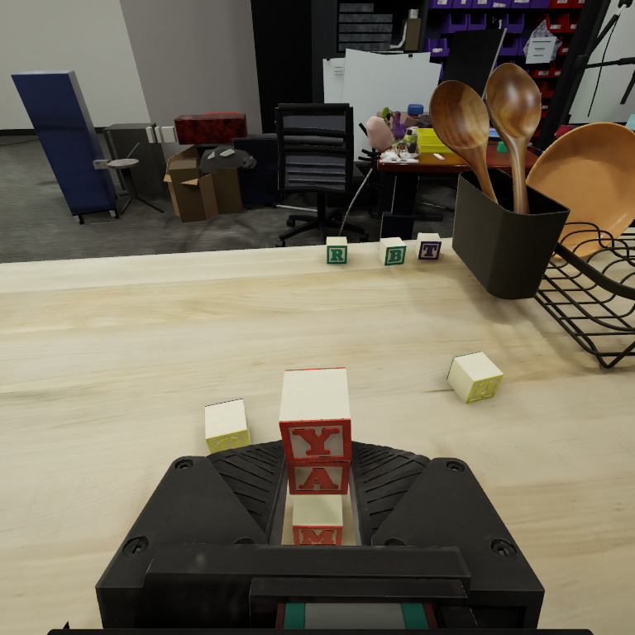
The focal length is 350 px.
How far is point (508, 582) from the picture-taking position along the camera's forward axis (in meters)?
0.088

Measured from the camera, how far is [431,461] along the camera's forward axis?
0.437 feet

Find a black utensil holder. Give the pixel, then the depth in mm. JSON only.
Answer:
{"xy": [526, 253], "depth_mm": 335}

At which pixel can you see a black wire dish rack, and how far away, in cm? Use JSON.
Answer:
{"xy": [630, 293], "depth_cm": 27.2}

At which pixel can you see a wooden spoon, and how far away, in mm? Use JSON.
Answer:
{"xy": [449, 99], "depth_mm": 373}

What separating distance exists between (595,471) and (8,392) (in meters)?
0.492

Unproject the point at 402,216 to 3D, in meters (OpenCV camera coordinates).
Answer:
(0.384, -0.459, 1.582)

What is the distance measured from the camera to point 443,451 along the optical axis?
0.882ft

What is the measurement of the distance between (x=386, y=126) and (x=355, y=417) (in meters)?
1.469

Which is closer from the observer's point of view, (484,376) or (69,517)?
(69,517)

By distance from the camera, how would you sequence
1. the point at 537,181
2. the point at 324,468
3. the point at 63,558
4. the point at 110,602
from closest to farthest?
the point at 110,602 < the point at 324,468 < the point at 63,558 < the point at 537,181

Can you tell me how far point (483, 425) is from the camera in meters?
0.288

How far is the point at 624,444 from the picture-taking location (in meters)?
0.273

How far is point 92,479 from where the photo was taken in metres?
0.253

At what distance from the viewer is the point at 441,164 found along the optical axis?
4.403 feet

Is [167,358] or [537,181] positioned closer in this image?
[167,358]

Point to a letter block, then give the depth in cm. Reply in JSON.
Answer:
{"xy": [303, 475], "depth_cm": 16.6}

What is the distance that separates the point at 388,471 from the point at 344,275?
14.23 inches

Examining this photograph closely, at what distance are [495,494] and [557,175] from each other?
44.5cm

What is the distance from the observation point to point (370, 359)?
1.151 ft

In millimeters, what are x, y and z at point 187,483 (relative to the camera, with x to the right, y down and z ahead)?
(-45, 58, 121)
